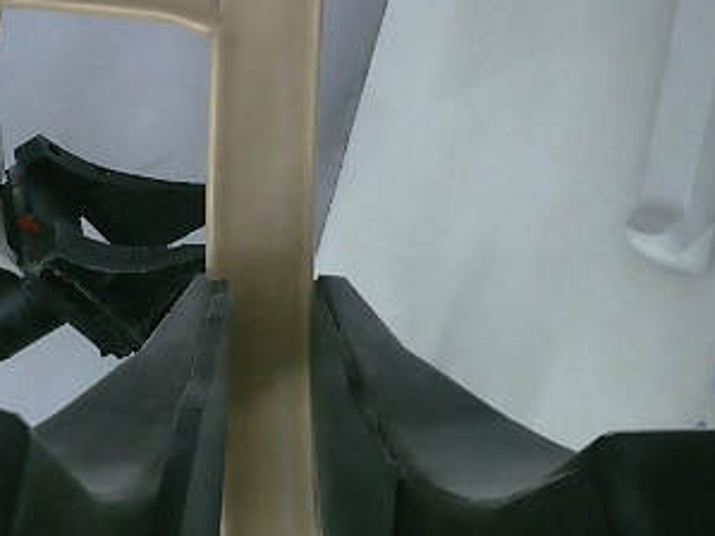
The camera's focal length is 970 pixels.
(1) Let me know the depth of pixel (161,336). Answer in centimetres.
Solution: 11.1 centimetres.
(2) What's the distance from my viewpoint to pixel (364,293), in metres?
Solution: 0.710 metres.
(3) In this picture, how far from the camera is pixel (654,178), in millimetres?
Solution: 464 millimetres.
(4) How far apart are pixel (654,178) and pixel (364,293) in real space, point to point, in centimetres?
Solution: 28.6 centimetres.
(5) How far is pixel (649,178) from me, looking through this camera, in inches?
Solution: 18.4 inches.
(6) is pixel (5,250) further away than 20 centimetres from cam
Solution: Yes.
